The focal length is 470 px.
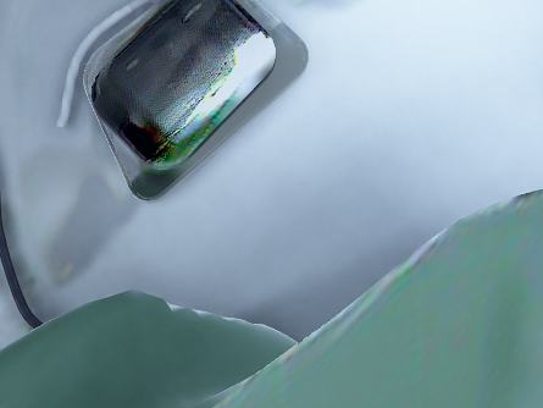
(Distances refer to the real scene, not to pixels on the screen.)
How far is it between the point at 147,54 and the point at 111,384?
0.169 m

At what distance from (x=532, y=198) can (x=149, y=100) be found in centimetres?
17.6

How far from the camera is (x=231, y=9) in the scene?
249 millimetres

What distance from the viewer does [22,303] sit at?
21.0 centimetres

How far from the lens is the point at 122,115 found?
229 millimetres

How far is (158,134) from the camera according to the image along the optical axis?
230mm

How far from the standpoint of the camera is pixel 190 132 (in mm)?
233

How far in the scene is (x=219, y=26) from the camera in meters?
0.246

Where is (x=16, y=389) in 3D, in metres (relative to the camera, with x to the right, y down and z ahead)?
(-0.065, 0.046, 0.117)

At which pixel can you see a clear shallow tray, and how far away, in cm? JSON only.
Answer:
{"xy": [150, 191], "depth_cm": 22.7}

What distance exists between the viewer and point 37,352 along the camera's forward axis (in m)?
0.125

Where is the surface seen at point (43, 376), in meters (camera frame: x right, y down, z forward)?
(-0.060, 0.045, 0.122)

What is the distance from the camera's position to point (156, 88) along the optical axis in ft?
0.770

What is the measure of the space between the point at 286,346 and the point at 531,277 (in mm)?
97
